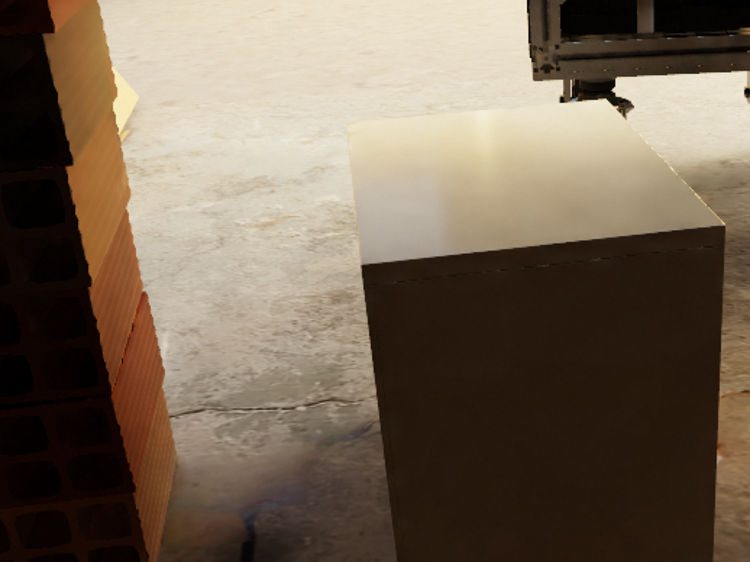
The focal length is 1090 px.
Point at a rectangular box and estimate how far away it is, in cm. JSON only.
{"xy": [590, 478], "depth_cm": 80.4}
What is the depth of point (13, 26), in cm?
72.8
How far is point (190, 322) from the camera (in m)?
1.388
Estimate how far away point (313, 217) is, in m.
1.747
